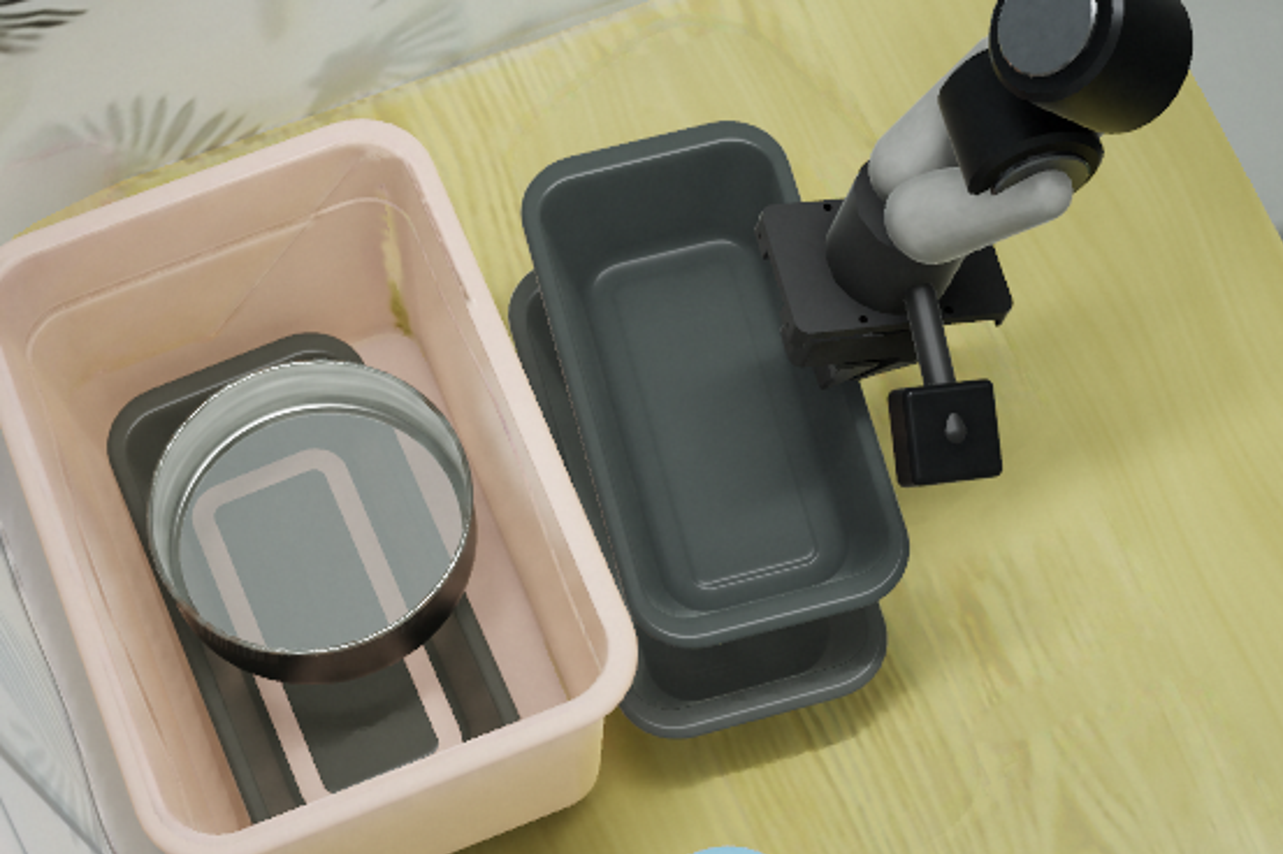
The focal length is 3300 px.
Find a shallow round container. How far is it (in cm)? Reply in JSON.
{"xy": [284, 493], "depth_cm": 153.6}
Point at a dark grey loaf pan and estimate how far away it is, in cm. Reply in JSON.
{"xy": [653, 342], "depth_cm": 155.8}
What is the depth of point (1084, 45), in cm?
127.4
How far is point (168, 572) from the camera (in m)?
1.511
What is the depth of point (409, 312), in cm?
160.8
